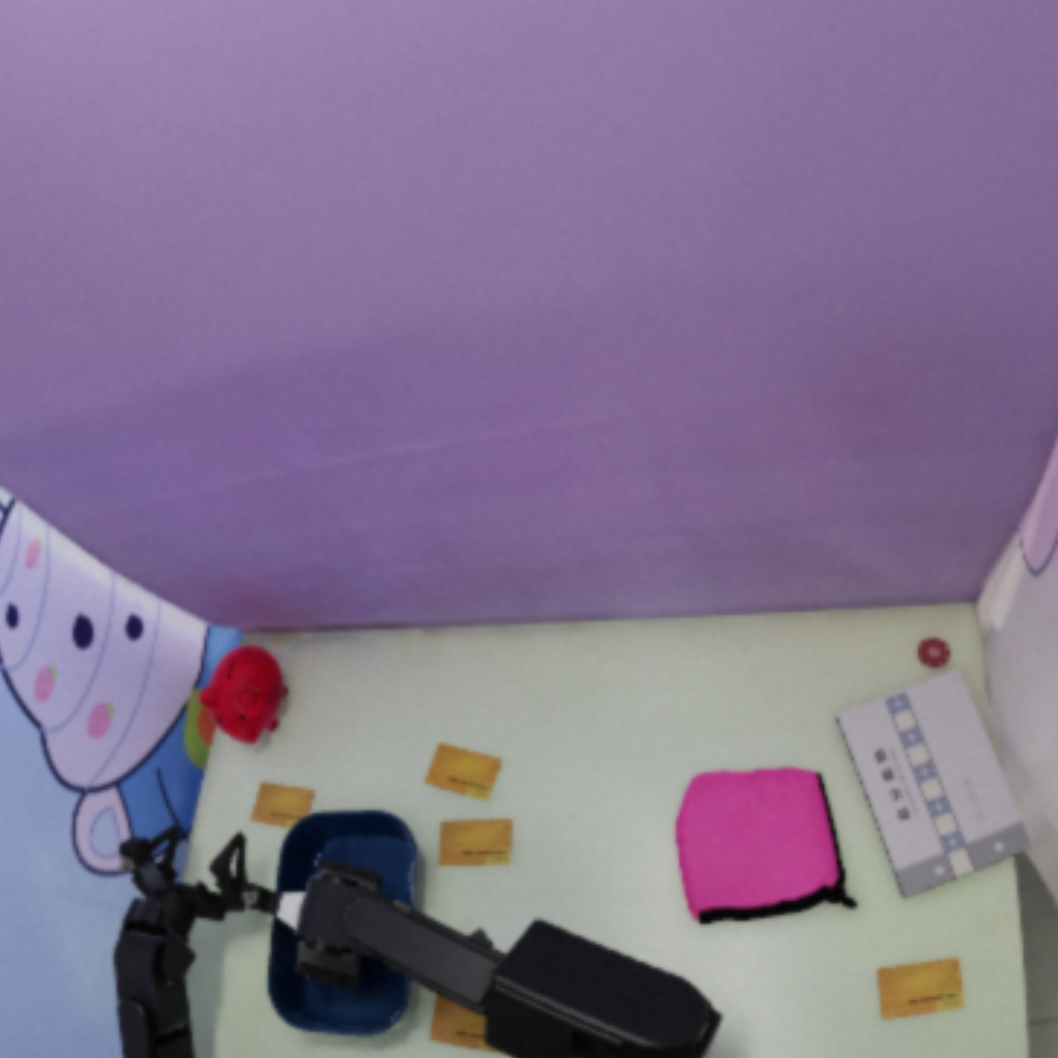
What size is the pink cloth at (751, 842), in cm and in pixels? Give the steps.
Actual size ≈ 16.9 cm
Edges: (679, 851), (836, 833)
Apparent size = √((836 - 679)² + (851 - 833)²) = 158 px
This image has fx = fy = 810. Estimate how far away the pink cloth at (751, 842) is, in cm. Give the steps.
Distance from the camera = focal length × actual size / apparent size = 810 × 16.9 / 158 = 86.6 cm
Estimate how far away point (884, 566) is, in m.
0.843
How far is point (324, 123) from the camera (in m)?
0.402
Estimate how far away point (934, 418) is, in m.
0.617
